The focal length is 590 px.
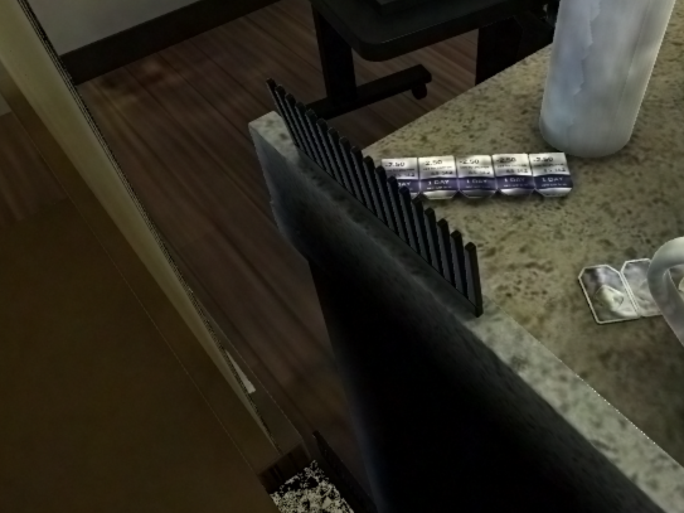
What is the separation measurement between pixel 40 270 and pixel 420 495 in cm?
130.7

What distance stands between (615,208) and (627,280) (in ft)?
0.21

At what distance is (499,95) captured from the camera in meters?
0.50

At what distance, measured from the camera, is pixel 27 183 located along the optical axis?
186.0cm

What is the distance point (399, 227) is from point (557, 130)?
21.7 centimetres

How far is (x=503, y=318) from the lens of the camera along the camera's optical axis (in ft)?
0.87

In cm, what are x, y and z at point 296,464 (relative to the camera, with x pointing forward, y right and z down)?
(118.5, -8.8, 42.0)

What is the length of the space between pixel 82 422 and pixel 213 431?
0.28 metres

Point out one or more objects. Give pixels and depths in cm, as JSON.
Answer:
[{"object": "black comb", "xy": [368, 182], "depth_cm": 28.3}]

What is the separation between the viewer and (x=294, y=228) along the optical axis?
0.42 metres

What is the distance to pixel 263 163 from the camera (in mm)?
399

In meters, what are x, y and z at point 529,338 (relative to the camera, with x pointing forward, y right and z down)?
(0.257, 0.086, 0.037)

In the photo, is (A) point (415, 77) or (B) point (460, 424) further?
(A) point (415, 77)

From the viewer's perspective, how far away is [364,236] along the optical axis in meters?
0.31

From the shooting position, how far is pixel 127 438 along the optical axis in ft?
4.04

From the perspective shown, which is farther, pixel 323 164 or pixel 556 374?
pixel 323 164

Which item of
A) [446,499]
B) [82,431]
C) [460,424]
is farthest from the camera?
[82,431]

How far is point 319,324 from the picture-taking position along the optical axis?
1.40 meters
